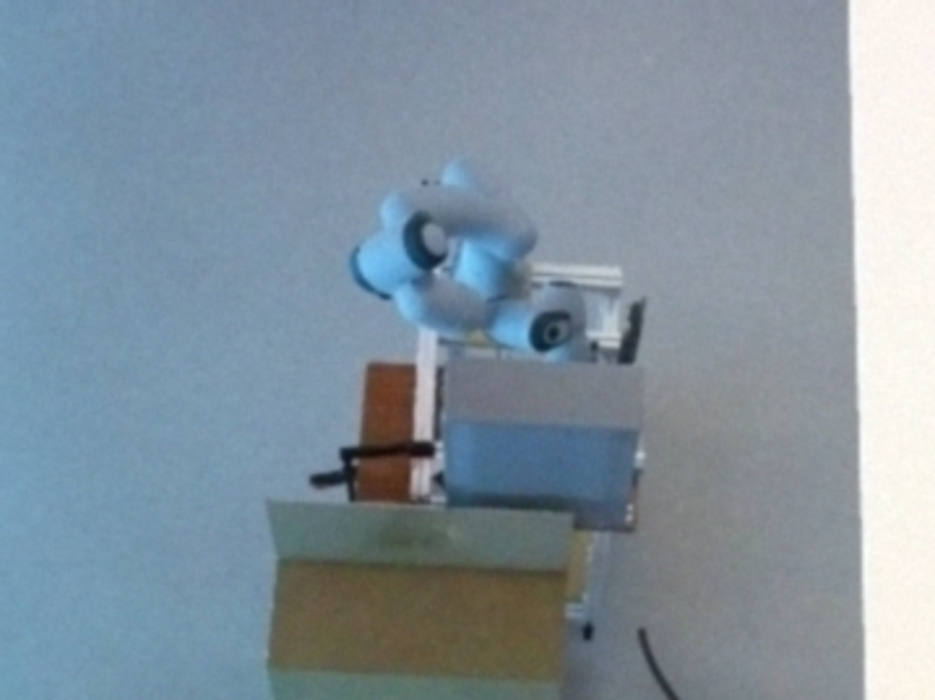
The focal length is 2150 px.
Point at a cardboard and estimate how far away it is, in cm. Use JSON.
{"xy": [446, 636], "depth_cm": 459.5}
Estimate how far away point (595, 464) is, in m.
4.281
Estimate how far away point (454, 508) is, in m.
4.391
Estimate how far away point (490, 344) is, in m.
4.727
